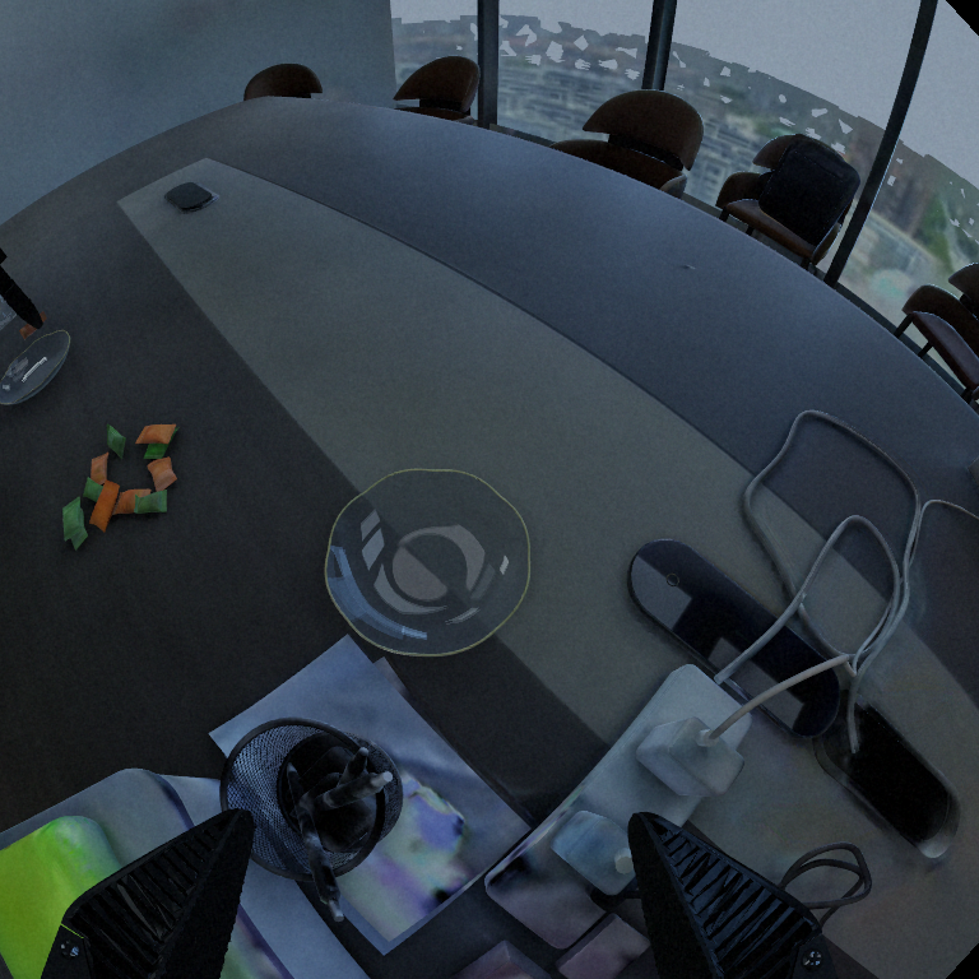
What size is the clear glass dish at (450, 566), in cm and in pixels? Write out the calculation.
True size ~ 15.4 cm
Opposite edges: (325, 562), (529, 562)
Size in the image = 529 - 325 = 204 px
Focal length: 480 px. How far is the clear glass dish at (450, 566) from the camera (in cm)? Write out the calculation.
Depth = focal length * true size / size in the image = 480 * 15.4 / 204 = 36.2 cm
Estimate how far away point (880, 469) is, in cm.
41.6
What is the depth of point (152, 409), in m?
0.48
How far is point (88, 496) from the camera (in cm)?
40.6
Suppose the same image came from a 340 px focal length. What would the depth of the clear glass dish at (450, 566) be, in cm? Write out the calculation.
Depth = focal length * true size / size in the image = 340 * 15.4 / 204 = 25.7 cm
